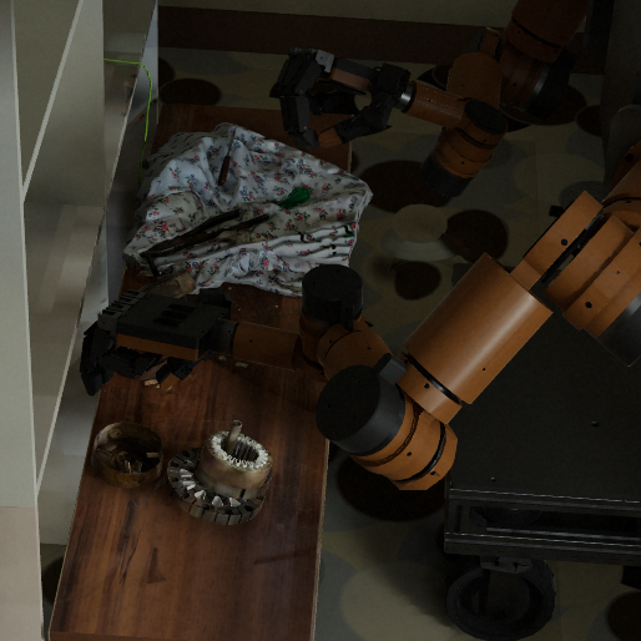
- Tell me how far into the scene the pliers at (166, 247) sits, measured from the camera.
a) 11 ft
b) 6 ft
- a
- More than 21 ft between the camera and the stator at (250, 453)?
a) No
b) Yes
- a
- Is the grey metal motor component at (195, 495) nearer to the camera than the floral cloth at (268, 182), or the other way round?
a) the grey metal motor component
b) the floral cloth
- a
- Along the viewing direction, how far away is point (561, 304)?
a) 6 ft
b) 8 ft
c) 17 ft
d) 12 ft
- b
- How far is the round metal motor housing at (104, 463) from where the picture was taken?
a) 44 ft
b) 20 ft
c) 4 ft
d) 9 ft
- d
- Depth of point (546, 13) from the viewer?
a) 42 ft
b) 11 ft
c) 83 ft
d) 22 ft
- b
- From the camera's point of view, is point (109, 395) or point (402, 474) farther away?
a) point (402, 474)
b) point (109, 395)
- b
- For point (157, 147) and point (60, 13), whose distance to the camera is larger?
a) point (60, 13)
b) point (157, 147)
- b
